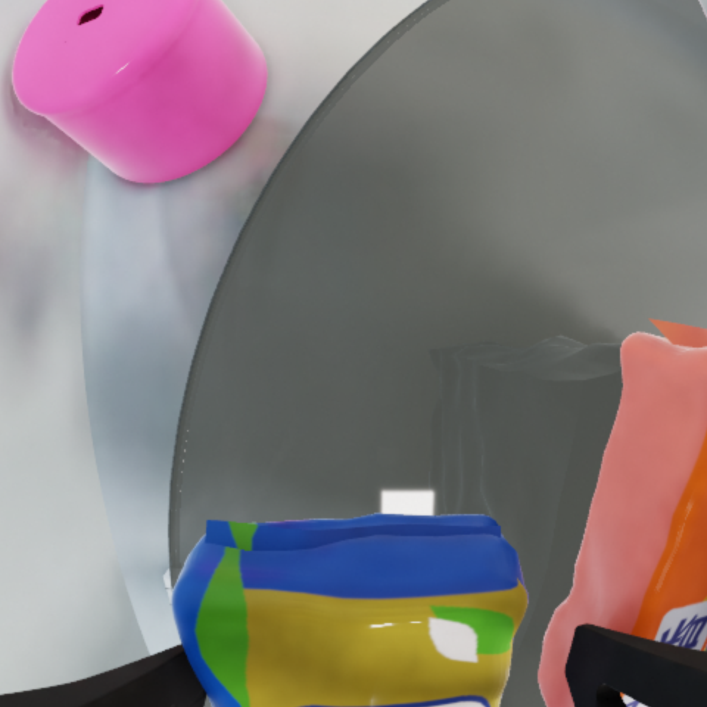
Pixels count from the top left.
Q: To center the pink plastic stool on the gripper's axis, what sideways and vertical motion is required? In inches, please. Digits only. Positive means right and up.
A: (-8, 13)
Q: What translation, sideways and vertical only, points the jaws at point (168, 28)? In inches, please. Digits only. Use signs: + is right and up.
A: (-7, 14)
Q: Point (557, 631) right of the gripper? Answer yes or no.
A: Yes
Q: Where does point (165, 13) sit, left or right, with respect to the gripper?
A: left
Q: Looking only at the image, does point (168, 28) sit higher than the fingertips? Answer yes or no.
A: Yes
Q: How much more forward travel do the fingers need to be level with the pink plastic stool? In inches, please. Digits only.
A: 9
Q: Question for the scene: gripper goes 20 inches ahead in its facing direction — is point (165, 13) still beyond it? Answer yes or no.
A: No
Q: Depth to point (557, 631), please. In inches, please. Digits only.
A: 4
